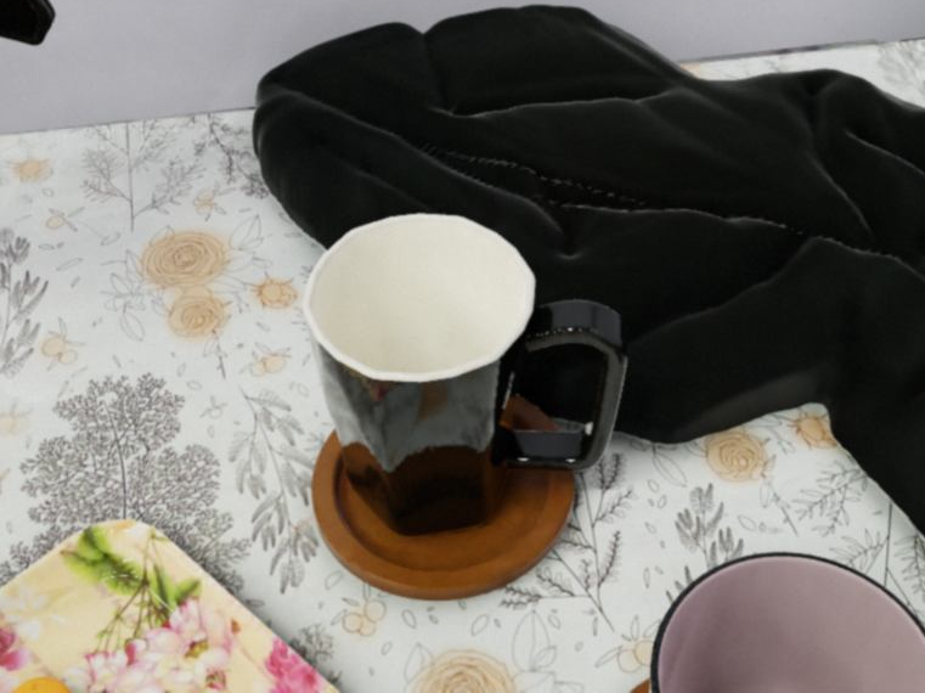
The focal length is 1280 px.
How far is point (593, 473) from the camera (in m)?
0.553
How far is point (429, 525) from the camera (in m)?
0.518
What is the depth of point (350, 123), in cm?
65.8
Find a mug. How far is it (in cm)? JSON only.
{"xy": [393, 296], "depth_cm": 51.8}
